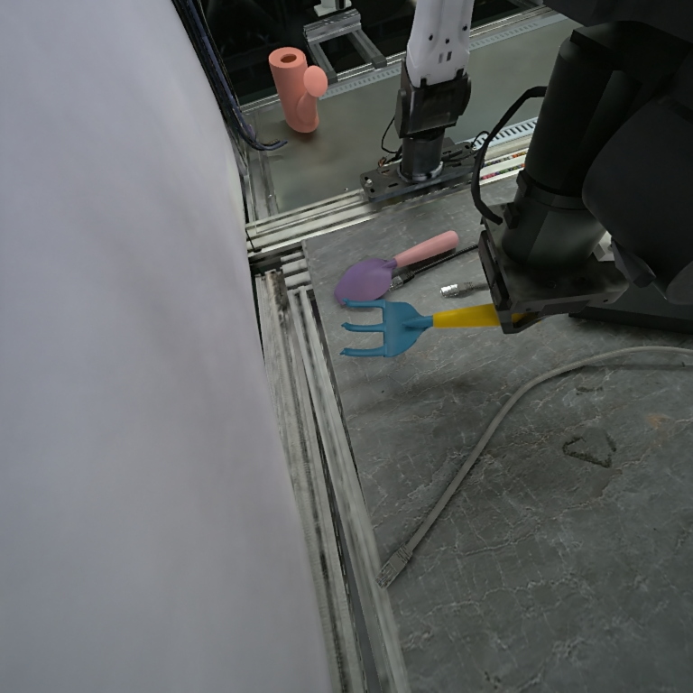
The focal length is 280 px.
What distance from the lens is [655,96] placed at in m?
0.096

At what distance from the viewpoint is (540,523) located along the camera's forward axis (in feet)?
0.850

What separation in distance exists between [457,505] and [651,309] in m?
0.303

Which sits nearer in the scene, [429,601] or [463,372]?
[429,601]

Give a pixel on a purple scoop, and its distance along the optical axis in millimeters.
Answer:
(363, 283), 385 millimeters

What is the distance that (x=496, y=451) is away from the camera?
29.1 cm

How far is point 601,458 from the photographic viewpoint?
10.78 inches

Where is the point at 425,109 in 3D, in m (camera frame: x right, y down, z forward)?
(0.100, -0.299, 0.348)

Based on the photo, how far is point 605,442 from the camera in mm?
279

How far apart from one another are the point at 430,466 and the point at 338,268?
30.5cm

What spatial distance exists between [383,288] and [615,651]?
39.5cm

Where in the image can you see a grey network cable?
(392,572)

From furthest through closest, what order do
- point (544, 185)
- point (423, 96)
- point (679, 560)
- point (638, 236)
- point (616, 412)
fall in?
1. point (423, 96)
2. point (616, 412)
3. point (679, 560)
4. point (544, 185)
5. point (638, 236)

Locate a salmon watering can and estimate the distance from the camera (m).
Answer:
(288, 76), 0.533 m

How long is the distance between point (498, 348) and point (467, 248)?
161 millimetres

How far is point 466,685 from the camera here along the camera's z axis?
0.729 ft

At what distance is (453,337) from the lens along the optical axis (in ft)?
1.163

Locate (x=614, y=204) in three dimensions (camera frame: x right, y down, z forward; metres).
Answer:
(0.105, -0.056, 0.108)

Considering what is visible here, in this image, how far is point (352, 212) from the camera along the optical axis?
0.493 meters

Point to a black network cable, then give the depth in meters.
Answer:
[406,277], 0.395 meters

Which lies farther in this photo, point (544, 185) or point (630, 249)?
point (544, 185)
